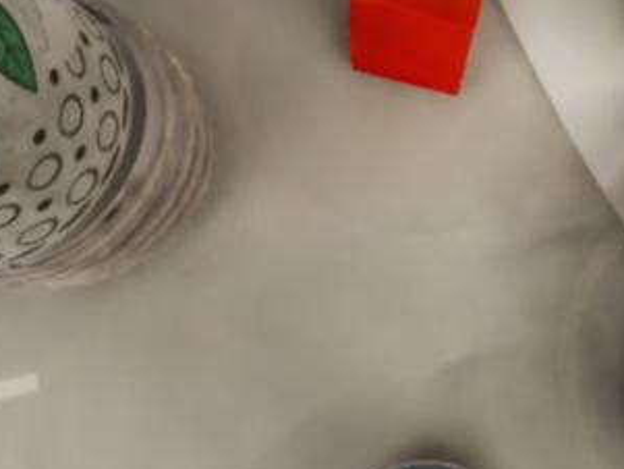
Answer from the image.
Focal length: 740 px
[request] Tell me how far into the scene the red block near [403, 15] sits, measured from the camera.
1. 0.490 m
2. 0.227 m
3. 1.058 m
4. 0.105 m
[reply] 2. 0.227 m
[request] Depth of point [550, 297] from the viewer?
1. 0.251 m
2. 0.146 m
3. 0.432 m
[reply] 1. 0.251 m
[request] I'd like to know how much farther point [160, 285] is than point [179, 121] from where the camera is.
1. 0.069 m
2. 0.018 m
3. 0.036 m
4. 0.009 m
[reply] 3. 0.036 m
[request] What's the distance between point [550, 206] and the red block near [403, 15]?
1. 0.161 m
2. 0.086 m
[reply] 2. 0.086 m
